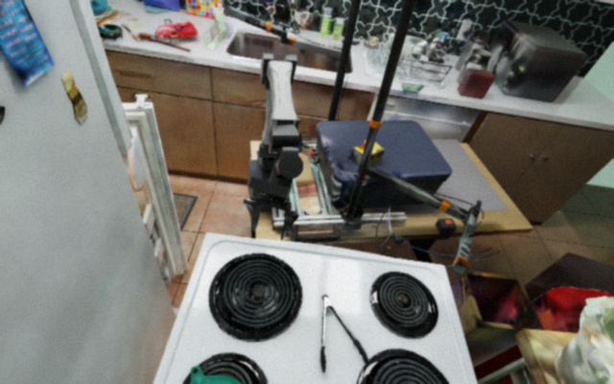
Find the real distance, not the image one, between the point at x=483, y=271 and the dark grey box at x=538, y=71. about 1.24 m
The dark grey box at x=538, y=71 — depth? about 1.75 m
which of the point at x=229, y=136 and the point at x=516, y=373 does the camera see from farther away the point at x=229, y=136
Could you estimate how far the point at x=483, y=271 is from the camera? about 2.11 m
Camera distance of the cupboard door at x=562, y=139? about 1.90 m
Is the point at x=543, y=42 farther from the camera than the point at x=535, y=301, or is it the other way around? the point at x=543, y=42
Does the cabinet drawer at x=159, y=74 fall at a range of less than 1.2 m from the camera? (yes/no) no
